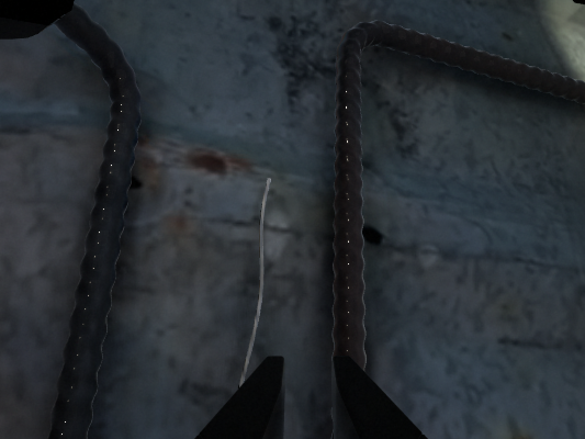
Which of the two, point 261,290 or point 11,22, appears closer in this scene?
point 11,22

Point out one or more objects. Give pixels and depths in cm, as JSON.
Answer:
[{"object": "brown rebar", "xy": [347, 156], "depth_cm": 20.2}, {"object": "grey rebar", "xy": [100, 256], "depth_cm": 16.4}]

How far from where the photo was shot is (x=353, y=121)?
20.9 cm

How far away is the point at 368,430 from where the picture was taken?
85 millimetres

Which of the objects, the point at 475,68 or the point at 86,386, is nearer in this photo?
the point at 86,386

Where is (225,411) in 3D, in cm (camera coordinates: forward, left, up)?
(9.2, 1.2, -3.4)

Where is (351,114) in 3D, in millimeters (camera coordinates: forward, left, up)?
(211, -25, 44)

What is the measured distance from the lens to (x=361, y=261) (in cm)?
18.5

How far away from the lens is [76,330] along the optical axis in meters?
0.154

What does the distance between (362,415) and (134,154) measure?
0.434 feet

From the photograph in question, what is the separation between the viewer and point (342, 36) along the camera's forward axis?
233mm

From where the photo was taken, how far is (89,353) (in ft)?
0.501

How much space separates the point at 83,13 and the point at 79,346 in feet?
0.365

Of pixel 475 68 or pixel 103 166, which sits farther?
pixel 475 68

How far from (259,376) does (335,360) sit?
0.060 ft

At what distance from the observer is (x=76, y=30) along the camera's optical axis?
0.176 metres

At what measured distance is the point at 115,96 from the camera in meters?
0.190
